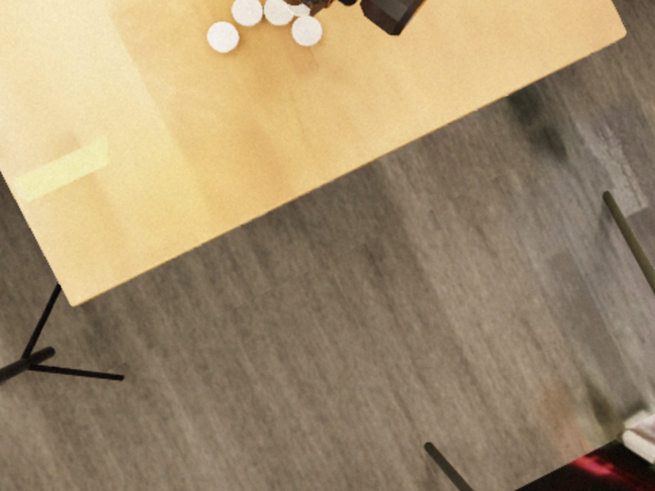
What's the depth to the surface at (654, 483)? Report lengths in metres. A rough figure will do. 1.2
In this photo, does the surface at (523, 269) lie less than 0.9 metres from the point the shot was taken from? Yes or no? no
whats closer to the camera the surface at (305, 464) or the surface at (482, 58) surface at (482, 58)
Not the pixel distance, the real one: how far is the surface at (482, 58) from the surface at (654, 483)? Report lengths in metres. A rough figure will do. 0.9
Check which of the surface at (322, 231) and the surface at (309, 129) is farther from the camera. surface at (322, 231)
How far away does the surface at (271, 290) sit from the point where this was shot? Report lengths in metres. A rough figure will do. 1.4
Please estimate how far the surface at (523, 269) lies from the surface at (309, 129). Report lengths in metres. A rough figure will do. 0.9
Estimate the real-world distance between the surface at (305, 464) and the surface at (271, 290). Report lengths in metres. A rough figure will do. 0.4
